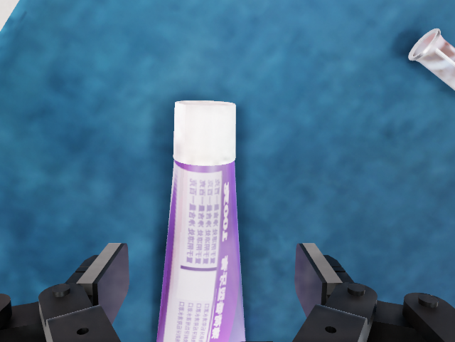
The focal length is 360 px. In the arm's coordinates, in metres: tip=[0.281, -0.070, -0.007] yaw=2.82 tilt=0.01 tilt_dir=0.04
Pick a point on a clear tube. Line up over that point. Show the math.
Clear tube: at (435, 49)
Going straight down, the gripper lands at: (214, 233)
Gap right in the image ≈ 0.112 m
Gap up in the image ≈ 0.094 m
Image right, in the arm's axes = (cos(yaw), sin(yaw)) = (cos(2.82), sin(2.82)) = (-0.949, 0.316)
Image up, in the arm's axes = (-sin(yaw), cos(yaw)) = (-0.316, -0.949)
Move = gap right × image right + gap up × image up = 0.112 × (-0.949, 0.316) + 0.094 × (-0.316, -0.949) = (-0.136, -0.054) m
Goal = tip + move = (0.281, -0.070) + (-0.136, -0.054) = (0.145, -0.124) m
Length of the move = √((-0.136)² + (-0.054)²) = 0.146 m
Lined up to begin with (within 0.02 m)? 0.146 ≥ 0.02, so no
